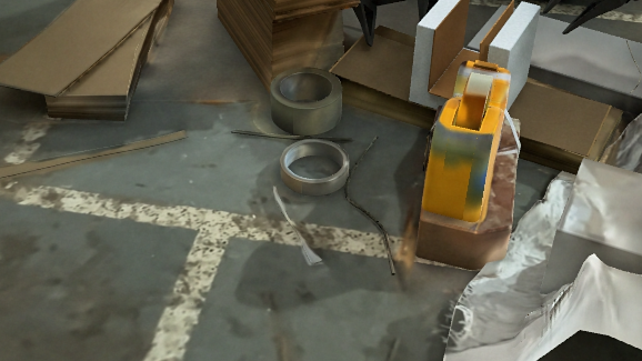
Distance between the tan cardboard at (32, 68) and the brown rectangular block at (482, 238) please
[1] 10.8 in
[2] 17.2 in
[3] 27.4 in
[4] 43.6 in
[3]
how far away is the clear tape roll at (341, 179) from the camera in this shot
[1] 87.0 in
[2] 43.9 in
[2]
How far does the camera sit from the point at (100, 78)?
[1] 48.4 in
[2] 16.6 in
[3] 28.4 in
[1]
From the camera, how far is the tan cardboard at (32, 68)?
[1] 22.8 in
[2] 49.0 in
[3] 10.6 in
[2]
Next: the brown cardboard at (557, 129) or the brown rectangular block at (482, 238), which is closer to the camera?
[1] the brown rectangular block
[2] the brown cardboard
[1]
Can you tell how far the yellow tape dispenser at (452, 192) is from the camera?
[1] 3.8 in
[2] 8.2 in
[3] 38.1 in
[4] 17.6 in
[3]
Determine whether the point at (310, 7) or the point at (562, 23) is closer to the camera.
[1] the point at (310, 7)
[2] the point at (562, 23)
[1]
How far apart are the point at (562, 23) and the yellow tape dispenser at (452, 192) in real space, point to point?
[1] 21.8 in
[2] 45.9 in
[1]
